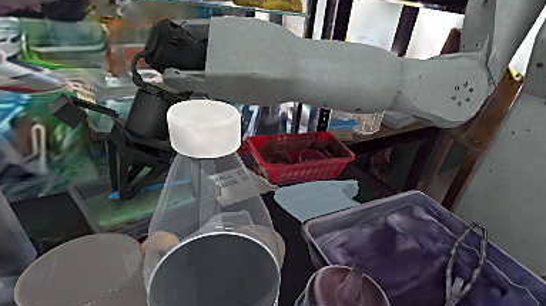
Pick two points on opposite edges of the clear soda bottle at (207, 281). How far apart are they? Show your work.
True span: about 8.4 cm
Edge pixels: (144, 281), (280, 281)
Span in the image = 280 - 144 = 136 px
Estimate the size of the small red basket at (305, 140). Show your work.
True span: about 19.5 cm
Edge pixels: (256, 160), (353, 155)
Span in the image = sqrt((353 - 256)^2 + (160 - 155)^2) = 97 px
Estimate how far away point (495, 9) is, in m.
0.42
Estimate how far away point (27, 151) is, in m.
0.39
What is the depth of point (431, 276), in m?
0.37
